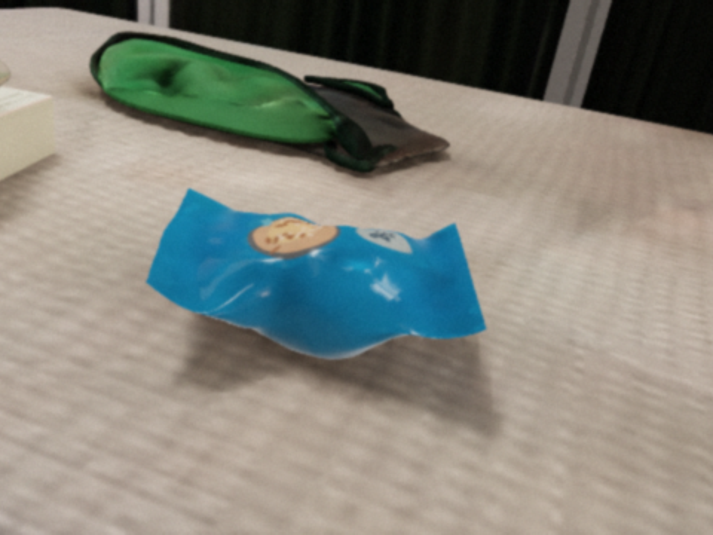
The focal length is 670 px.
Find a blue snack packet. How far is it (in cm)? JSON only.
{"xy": [284, 269], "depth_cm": 18.0}
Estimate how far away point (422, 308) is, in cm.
17.6
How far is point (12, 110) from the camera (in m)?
0.28
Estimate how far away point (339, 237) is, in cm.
18.5
